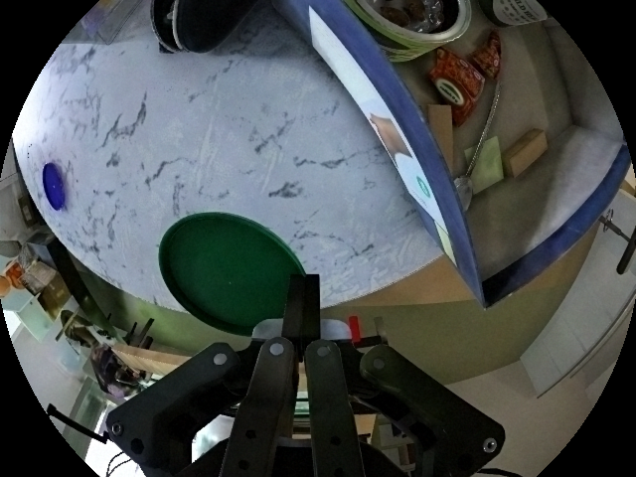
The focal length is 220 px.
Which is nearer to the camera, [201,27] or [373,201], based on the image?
[201,27]

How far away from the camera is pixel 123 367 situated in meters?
0.371

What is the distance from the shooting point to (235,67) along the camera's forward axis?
143 mm

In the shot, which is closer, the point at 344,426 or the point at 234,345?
the point at 344,426

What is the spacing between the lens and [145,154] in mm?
177

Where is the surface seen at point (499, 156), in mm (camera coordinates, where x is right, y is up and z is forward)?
(196, 89, 173)

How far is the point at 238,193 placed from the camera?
8.07 inches

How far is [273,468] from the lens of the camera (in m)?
0.034

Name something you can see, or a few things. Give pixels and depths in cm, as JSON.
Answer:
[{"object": "wooden block", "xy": [513, 159], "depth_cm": 16.0}, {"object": "teaspoon", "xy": [462, 183], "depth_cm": 19.1}, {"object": "red packet", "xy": [464, 67], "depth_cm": 12.7}, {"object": "red sachet", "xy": [445, 84], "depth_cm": 13.9}, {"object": "green round lid", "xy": [239, 275], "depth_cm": 11.0}]

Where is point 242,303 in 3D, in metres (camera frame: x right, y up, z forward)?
(-0.044, -0.038, 0.121)

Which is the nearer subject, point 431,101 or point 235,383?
point 235,383

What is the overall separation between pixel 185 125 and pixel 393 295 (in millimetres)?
1328

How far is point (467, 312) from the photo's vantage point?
4.606 feet

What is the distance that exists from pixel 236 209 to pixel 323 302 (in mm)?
160

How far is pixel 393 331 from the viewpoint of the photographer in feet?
4.807

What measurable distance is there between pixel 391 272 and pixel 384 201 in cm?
9.4

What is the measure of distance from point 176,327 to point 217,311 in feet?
6.339

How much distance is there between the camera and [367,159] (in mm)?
189
